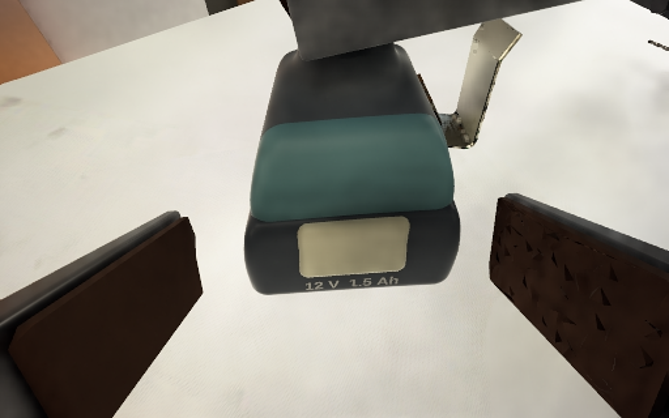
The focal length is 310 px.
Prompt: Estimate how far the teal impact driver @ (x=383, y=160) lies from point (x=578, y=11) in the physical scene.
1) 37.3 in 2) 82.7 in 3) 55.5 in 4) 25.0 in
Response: 4

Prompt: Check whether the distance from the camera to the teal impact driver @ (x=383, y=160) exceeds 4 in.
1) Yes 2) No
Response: 2

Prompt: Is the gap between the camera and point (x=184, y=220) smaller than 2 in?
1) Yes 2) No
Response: 2

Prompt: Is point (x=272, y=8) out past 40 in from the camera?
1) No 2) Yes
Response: 1

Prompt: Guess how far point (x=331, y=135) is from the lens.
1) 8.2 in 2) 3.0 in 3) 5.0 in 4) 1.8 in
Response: 2

